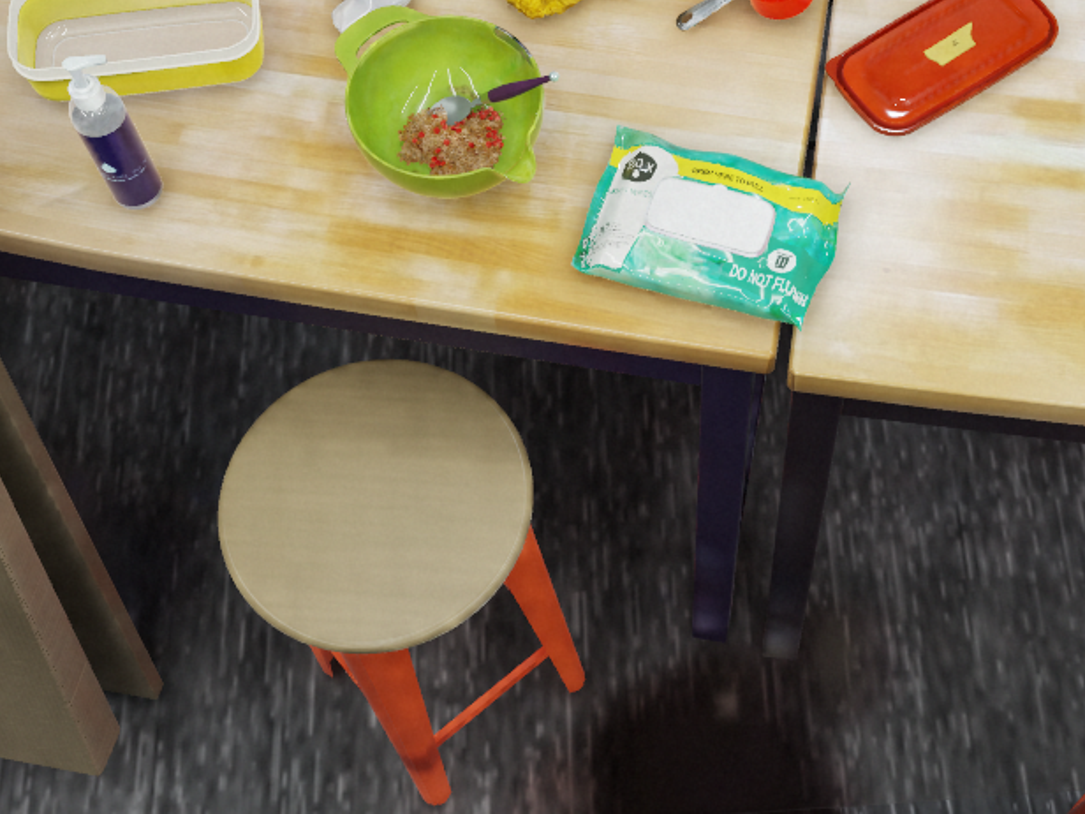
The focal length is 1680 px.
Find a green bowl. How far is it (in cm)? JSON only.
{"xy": [448, 48], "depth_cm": 166.1}
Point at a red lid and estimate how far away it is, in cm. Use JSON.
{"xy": [969, 29], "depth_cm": 172.9}
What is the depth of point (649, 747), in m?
2.357
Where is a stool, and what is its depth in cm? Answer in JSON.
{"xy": [339, 504], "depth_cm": 181.0}
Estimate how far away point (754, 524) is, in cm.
251.7
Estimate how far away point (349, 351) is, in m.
2.643
